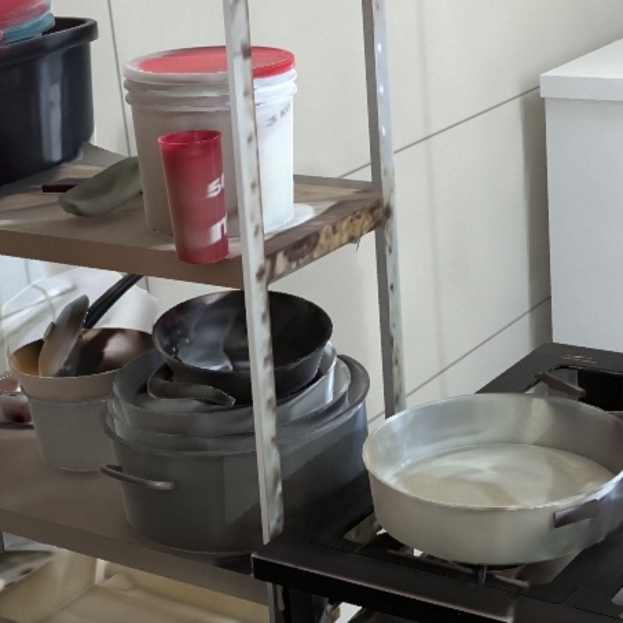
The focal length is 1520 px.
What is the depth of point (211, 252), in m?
1.60
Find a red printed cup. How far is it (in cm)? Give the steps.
Position in the image: (182, 162)
Edge pixels: (189, 130), (197, 263)
Size in pixels = √((197 - 189)² + (263 - 130)²) = 133 px
Actual size ≈ 14.3 cm
Distance from the camera = focal length · actual size / size in pixels = 1520 · 14.3 / 133 = 163.4 cm
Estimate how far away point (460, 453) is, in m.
1.81
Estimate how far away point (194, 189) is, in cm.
157.5
